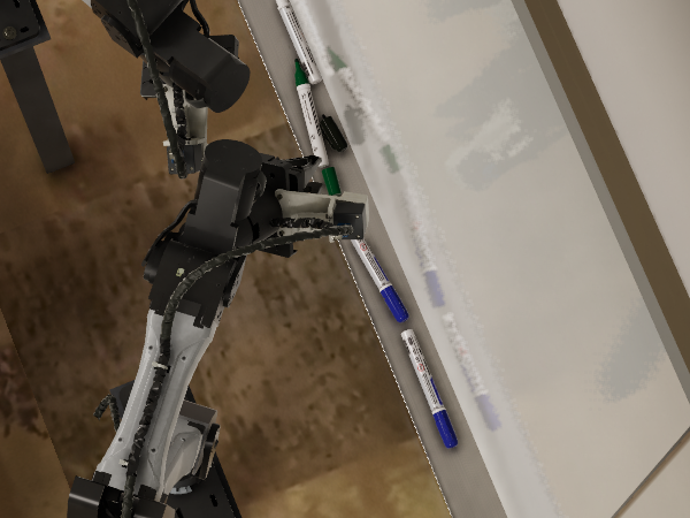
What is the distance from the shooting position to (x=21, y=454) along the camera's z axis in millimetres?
3687

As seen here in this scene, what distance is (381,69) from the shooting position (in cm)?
243.7

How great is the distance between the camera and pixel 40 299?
373.7 centimetres

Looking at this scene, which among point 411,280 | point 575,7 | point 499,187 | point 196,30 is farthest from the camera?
point 411,280

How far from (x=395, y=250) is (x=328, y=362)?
0.836 m

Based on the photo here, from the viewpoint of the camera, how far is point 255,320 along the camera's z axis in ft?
12.246

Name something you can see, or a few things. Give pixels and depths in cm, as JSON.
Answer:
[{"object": "green marker", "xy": [305, 101], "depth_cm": 293.3}, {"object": "blue marker", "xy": [376, 275], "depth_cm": 288.8}, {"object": "blue cap", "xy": [443, 425], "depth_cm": 284.7}, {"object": "black cap", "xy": [336, 141], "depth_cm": 292.2}]

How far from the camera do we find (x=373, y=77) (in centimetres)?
251.6

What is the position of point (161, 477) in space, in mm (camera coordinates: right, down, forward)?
(-173, 205, 2428)

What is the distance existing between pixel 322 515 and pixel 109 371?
1.216 ft

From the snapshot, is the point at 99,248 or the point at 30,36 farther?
the point at 99,248

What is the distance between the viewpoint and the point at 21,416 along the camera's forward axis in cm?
370.0

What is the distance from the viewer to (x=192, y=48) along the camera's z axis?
252.8 centimetres

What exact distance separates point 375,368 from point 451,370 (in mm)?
902

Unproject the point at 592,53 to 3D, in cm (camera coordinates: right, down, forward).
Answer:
(16.0, -13.2, 166.3)

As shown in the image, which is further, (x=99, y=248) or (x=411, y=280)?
(x=99, y=248)

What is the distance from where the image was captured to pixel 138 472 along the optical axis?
2.414 meters

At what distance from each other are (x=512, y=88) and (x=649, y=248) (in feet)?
0.654
